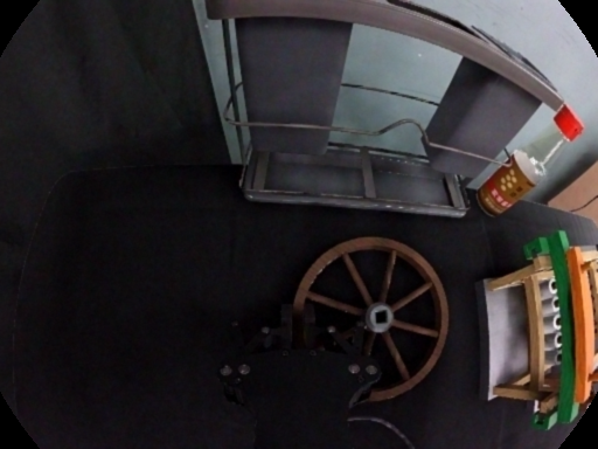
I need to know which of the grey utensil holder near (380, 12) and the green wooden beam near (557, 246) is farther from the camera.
the green wooden beam
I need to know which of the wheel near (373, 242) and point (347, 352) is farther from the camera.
the wheel near (373, 242)
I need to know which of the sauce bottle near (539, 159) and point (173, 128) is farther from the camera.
point (173, 128)
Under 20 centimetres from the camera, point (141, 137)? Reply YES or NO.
NO
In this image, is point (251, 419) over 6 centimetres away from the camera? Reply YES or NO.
YES
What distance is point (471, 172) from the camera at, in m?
0.171 metres
